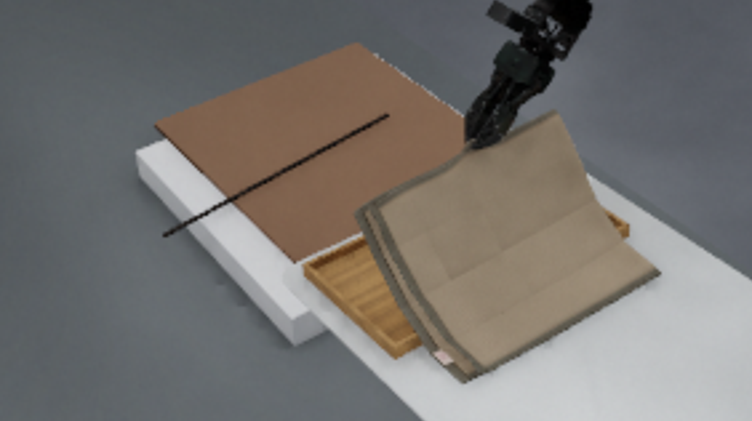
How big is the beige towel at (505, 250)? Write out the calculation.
True span ≈ 32.5 cm
Opposite edges: (450, 157), (556, 335)
Span in the image = √((556 - 450)² + (335 - 157)²) = 207 px
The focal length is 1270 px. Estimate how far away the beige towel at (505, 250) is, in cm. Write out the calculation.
Depth = focal length × true span / span in the image = 1270 × 32.5 / 207 = 199.4 cm
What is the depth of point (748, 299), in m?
1.992
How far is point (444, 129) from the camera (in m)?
3.641
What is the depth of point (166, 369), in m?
3.101
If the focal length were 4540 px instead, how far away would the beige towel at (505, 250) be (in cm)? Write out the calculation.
Depth = focal length × true span / span in the image = 4540 × 32.5 / 207 = 712.8 cm
